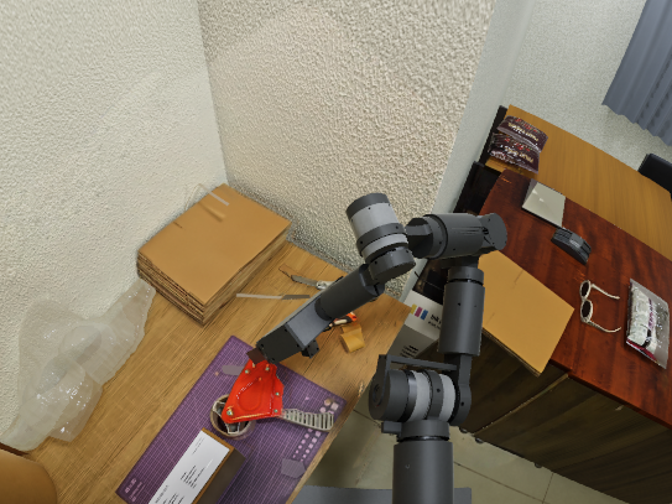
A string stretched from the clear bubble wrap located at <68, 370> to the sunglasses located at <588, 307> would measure 1.31 meters.
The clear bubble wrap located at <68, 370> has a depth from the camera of 0.66 meters.
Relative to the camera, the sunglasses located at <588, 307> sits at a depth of 0.92 meters.
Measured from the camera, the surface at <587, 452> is 1.07 meters away.
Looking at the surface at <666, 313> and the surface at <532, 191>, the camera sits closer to the surface at <666, 313>.
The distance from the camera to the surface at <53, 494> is 0.55 meters.
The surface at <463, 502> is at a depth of 1.01 meters.
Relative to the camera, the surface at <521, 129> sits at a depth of 1.46 meters.
